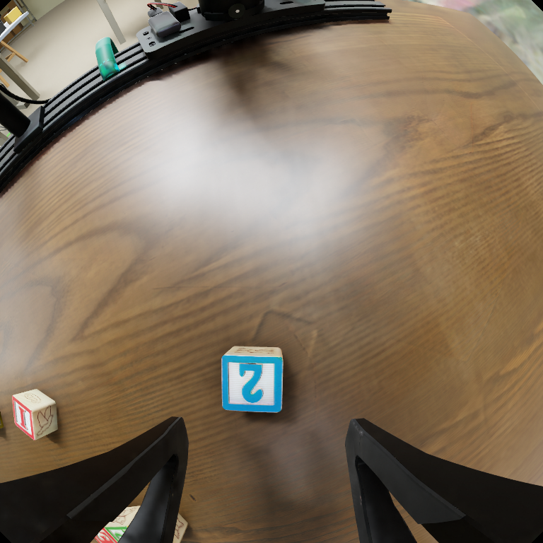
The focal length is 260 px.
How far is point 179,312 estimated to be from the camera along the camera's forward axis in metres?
0.153

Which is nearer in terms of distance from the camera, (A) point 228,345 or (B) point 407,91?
(A) point 228,345

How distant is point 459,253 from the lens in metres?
0.155

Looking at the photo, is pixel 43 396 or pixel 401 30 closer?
pixel 43 396

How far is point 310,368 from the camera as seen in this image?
0.482 feet

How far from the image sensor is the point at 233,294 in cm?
15.4

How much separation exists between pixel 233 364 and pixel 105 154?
19.5cm

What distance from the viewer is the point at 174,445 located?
0.209 ft

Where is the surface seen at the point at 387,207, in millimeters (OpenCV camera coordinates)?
(79, -44, 161)

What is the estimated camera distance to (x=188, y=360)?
0.149 meters

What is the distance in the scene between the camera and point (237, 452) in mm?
139

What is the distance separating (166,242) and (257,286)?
0.067 meters

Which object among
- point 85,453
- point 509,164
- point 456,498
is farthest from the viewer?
point 509,164

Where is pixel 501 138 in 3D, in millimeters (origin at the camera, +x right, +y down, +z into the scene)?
(246, -142, 172)

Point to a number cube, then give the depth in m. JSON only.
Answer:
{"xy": [244, 388], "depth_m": 0.117}

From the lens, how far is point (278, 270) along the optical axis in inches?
6.13

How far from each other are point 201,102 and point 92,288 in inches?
6.65

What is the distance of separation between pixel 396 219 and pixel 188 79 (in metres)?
0.213
